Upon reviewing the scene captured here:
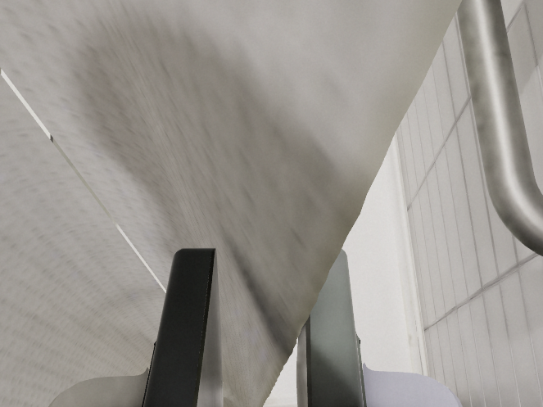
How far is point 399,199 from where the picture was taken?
1.450 m

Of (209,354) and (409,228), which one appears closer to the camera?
(209,354)

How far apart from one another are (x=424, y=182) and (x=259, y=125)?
3.854 feet

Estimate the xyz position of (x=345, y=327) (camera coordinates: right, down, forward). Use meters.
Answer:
(0.010, 0.017, 0.099)

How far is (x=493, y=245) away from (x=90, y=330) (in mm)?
583

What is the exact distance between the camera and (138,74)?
0.113 m

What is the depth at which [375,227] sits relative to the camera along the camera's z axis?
1463mm

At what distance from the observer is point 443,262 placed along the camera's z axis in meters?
1.113

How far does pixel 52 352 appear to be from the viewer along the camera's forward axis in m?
0.357

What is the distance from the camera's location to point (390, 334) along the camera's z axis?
4.593 feet

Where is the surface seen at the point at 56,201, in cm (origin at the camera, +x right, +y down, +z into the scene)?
(-7.3, -0.1, 24.9)

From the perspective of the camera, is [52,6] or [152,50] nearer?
[152,50]

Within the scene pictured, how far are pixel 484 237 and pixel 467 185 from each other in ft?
0.290

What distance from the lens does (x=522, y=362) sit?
2.558ft

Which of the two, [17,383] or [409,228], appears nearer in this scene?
[17,383]

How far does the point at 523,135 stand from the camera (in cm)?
58.7

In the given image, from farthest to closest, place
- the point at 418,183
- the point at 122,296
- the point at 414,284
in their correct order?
the point at 414,284
the point at 418,183
the point at 122,296

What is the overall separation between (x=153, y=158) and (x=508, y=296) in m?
0.706

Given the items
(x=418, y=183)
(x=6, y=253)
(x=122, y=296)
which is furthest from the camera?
(x=418, y=183)

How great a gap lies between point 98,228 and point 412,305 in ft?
3.878

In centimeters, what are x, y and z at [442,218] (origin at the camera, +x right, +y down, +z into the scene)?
(25.9, 2.2, 109.6)

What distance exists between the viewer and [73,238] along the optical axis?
0.286m

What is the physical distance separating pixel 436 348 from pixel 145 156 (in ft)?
3.635
